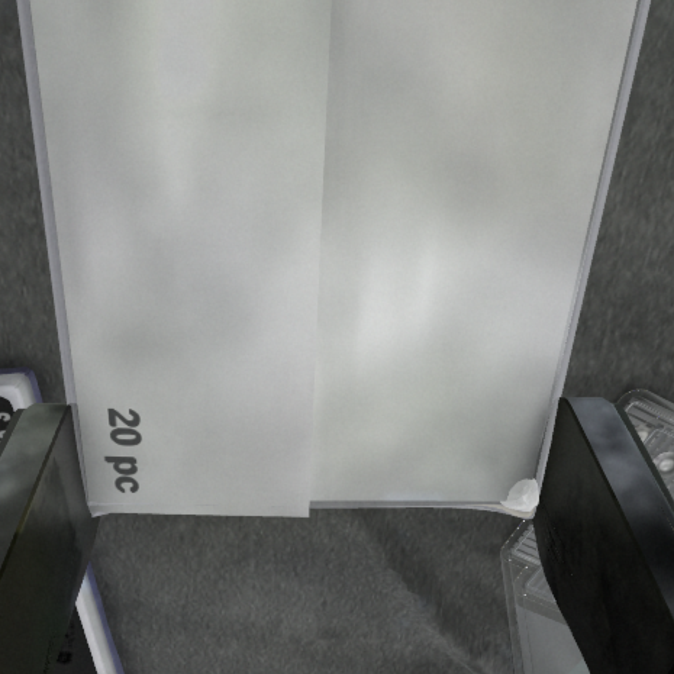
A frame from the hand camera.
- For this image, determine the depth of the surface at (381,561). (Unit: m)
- Somewhere near 0.251 m.
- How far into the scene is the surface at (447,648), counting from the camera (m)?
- The camera is 0.275 m from the surface at (447,648).
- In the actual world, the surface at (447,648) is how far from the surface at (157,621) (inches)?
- I get 4.5 in.
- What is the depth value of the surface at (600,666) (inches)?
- That's 3.3 in.
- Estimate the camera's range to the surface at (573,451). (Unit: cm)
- 9.2 cm, roughly.
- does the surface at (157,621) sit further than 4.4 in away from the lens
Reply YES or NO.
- YES
